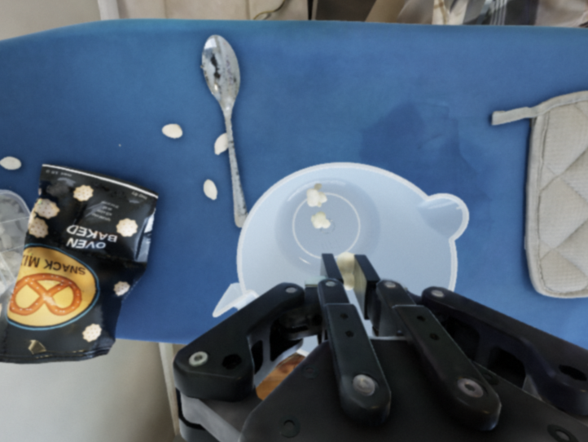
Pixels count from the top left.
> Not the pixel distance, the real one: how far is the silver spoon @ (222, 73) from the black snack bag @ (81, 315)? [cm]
24.5 cm.
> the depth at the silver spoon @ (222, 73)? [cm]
24.7 cm.
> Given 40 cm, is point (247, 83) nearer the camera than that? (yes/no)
Yes.
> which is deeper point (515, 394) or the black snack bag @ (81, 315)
The black snack bag @ (81, 315).
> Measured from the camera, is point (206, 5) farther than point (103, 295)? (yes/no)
Yes.
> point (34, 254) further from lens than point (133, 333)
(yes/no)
No.
